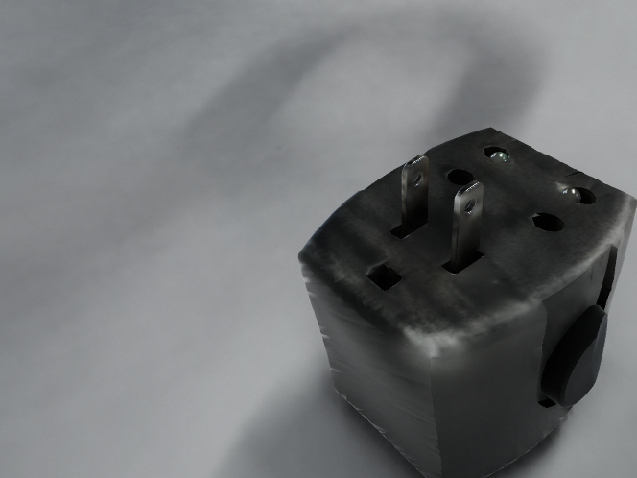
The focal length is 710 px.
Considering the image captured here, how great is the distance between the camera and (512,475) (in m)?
0.157

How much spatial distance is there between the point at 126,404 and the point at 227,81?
0.160 m

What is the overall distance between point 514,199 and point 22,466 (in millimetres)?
131

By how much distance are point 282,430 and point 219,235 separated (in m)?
0.076

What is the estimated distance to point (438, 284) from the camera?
13.3 cm

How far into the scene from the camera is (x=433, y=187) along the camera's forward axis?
15.4 centimetres

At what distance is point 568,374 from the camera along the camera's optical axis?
0.461 feet

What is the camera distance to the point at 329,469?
163 millimetres

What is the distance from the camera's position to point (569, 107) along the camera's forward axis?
0.846 feet

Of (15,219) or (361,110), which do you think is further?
(361,110)

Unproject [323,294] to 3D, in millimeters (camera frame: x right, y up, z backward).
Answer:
(1, -11, -141)

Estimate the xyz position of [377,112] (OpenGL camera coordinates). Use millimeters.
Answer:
(22, 48, -269)

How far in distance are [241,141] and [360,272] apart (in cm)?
14.1

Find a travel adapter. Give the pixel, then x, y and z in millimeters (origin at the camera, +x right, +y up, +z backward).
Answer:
[424,290], at (20, -10, -132)

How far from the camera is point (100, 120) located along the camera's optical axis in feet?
0.943

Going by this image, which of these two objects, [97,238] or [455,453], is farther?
[97,238]

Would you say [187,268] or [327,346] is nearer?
[327,346]

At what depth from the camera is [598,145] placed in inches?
9.45
